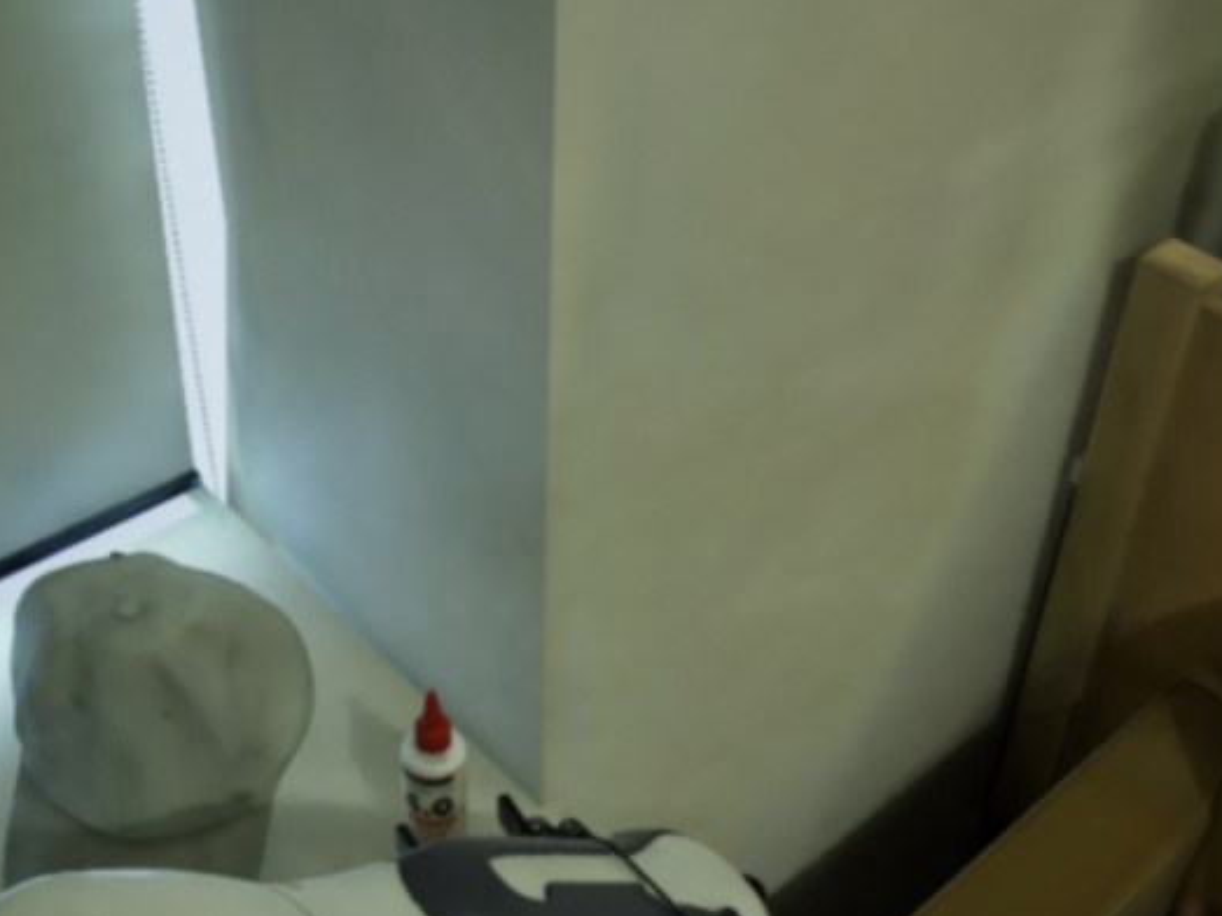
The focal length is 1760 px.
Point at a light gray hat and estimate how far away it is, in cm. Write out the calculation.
Position in the image: (85, 634)
Endpoints: (14, 719), (307, 729)
Span in pixels = √((307 − 14)² + (729 − 719)²) = 293 px
Real span ≈ 18.1 cm
Distance from the camera = focal length × real span / span in pixels = 1760 × 18.1 / 293 = 108.7 cm
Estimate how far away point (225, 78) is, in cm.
114.7
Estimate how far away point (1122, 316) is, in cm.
135.5
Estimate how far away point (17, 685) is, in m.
1.092
